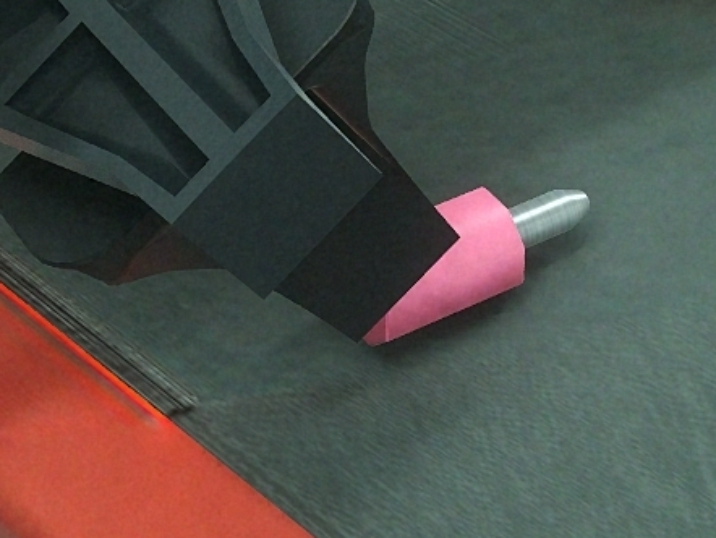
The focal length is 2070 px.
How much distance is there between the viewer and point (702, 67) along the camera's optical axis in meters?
0.435

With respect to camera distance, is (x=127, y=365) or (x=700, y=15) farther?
(x=700, y=15)

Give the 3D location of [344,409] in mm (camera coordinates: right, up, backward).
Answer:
(-2, -25, -362)

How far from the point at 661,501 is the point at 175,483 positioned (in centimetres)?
8.2

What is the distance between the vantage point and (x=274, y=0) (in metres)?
0.262

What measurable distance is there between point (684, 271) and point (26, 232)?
16.1cm

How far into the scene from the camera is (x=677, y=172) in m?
0.409

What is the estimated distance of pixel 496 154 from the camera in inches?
16.31

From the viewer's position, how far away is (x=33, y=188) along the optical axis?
0.265 metres

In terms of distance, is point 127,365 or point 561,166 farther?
point 561,166

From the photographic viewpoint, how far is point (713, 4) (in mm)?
453

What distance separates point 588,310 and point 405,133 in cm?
6.3

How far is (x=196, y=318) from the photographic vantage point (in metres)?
0.381

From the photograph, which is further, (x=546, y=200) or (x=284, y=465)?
(x=546, y=200)

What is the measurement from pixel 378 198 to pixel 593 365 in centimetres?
8.1

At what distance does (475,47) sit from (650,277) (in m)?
0.081

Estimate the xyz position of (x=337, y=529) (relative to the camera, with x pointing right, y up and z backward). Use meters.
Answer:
(-0.003, -0.043, -0.342)

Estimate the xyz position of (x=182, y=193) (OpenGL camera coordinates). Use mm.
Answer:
(-19, 8, -222)

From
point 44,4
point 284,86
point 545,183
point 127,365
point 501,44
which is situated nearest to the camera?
point 284,86

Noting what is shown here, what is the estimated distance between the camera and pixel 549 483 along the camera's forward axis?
0.347 metres

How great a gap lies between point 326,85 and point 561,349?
12.2 cm

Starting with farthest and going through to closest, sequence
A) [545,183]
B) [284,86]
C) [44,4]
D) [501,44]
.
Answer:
[501,44] > [545,183] > [44,4] > [284,86]

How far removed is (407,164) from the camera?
16.25 inches
